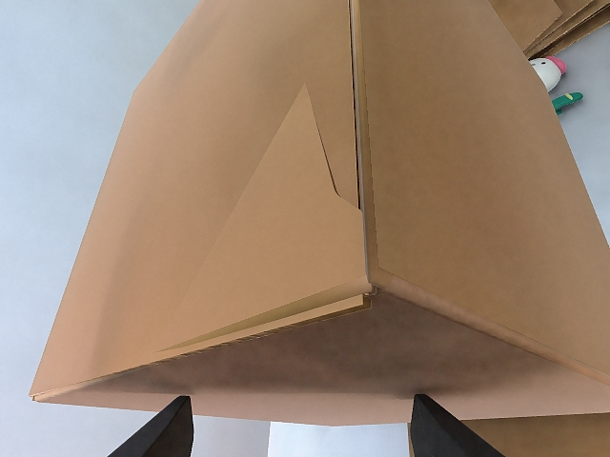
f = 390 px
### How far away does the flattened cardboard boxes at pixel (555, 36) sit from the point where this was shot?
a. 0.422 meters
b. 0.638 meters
a. 0.422 meters

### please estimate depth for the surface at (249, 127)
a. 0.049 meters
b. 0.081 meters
b. 0.081 meters

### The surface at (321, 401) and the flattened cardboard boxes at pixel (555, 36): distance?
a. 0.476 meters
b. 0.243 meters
a. 0.476 meters

